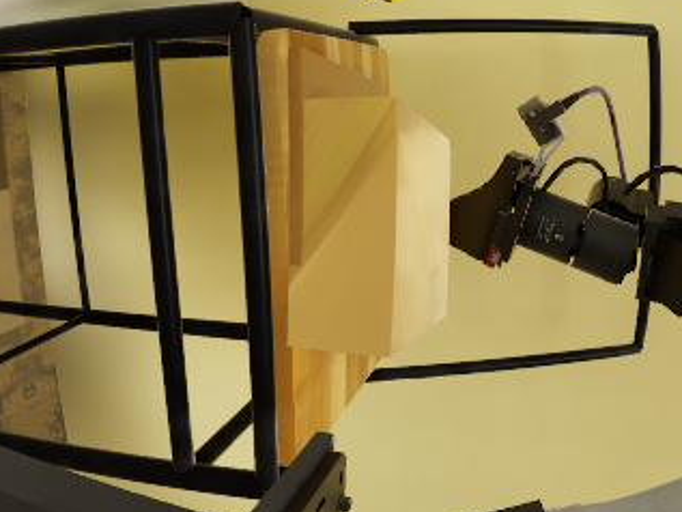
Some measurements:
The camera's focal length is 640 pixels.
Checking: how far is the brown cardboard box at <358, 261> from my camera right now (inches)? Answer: 16.0in
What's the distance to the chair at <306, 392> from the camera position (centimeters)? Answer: 47.1cm
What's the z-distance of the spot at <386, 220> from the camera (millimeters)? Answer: 397mm
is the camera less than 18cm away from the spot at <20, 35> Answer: no
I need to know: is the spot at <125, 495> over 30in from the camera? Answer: no
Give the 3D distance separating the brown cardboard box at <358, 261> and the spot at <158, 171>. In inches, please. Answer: 5.8in
